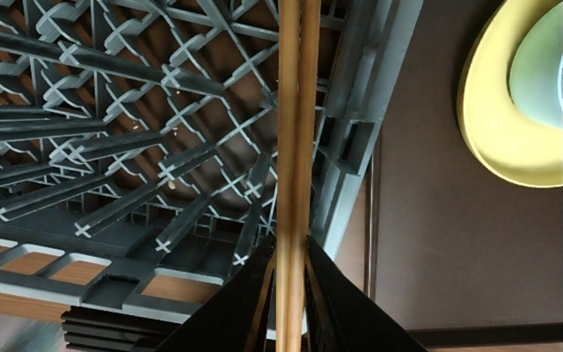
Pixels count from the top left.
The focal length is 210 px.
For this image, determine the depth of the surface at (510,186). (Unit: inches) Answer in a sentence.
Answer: In camera coordinates, the surface at (510,186) has a depth of 8.5 in.
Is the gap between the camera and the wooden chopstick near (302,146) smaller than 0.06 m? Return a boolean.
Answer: False
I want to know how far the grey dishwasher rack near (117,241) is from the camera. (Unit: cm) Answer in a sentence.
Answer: In this image, the depth of the grey dishwasher rack near (117,241) is roughly 19.4 cm.
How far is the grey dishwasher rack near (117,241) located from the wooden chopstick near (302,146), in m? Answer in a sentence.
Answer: The segment joining the grey dishwasher rack near (117,241) and the wooden chopstick near (302,146) has a length of 0.207 m.
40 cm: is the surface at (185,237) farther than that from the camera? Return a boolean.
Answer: False
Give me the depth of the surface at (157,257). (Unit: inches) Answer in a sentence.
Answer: The surface at (157,257) lies at roughly 7.9 in from the camera.
